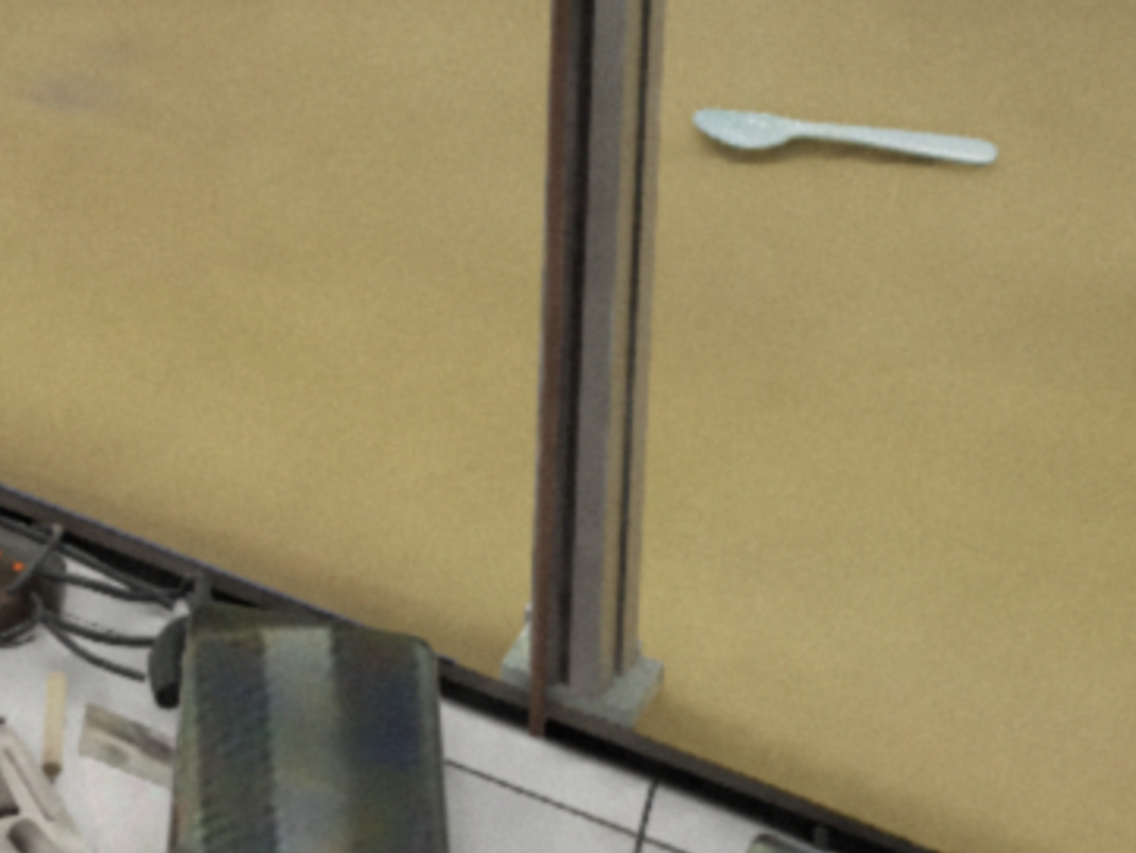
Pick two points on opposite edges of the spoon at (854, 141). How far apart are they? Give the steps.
Actual span ≈ 15.8 cm
Edges: (699, 127), (997, 154)
Span in pixels = √((997 - 699)² + (154 - 127)²) = 299 px
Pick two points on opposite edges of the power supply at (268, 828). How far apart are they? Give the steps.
Actual span ≈ 13.1 cm
Edges: (170, 819), (449, 845)
Span in pixels = √((449 - 170)² + (845 - 819)²) = 280 px
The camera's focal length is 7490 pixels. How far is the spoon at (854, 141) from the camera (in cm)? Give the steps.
Distance from the camera = focal length × actual span / span in pixels = 7490 × 15.8 / 299 = 395.8 cm
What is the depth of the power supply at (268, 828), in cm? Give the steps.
Distance from the camera = focal length × actual span / span in pixels = 7490 × 13.1 / 280 = 350.4 cm
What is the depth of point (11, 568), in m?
3.667
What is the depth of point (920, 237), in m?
3.904
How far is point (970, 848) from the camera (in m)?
3.509
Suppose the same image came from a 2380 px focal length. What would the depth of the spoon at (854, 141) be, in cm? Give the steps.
Distance from the camera = focal length × actual span / span in pixels = 2380 × 15.8 / 299 = 125.8 cm
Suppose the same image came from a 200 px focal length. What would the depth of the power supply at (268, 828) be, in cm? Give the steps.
Distance from the camera = focal length × actual span / span in pixels = 200 × 13.1 / 280 = 9.4 cm
